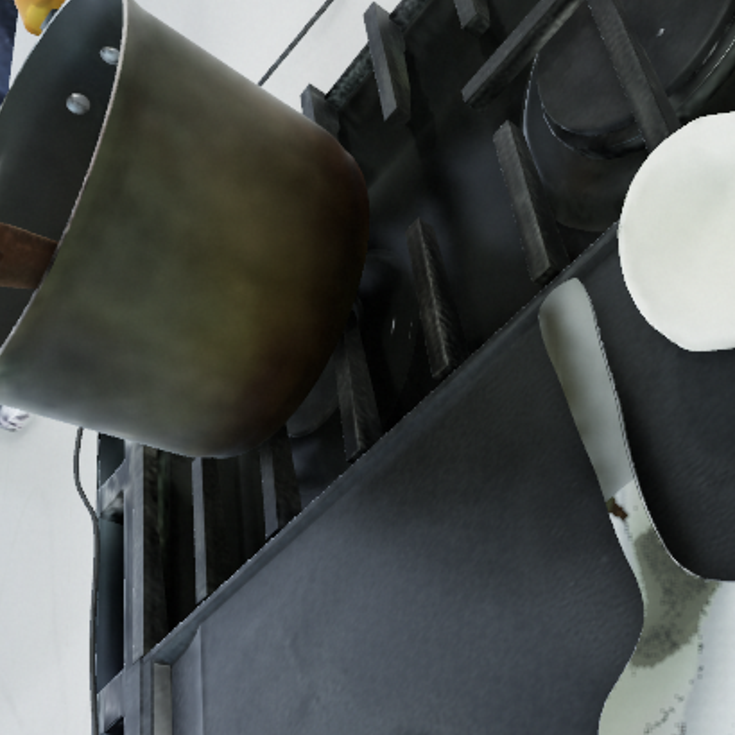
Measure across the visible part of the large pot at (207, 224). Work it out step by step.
True size ≈ 16.7 cm
Opposite edges: (124, 439), (185, 38)
Size in pixels = √((185 - 124)² + (439 - 38)²) = 406 px
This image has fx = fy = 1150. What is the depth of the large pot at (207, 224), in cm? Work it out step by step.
Depth = focal length × true size / size in pixels = 1150 × 16.7 / 406 = 47.3 cm
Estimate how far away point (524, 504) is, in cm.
38.8
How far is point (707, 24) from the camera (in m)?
0.426
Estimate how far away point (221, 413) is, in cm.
49.4
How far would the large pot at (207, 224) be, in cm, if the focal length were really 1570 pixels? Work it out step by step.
Depth = focal length × true size / size in pixels = 1570 × 16.7 / 406 = 64.6 cm
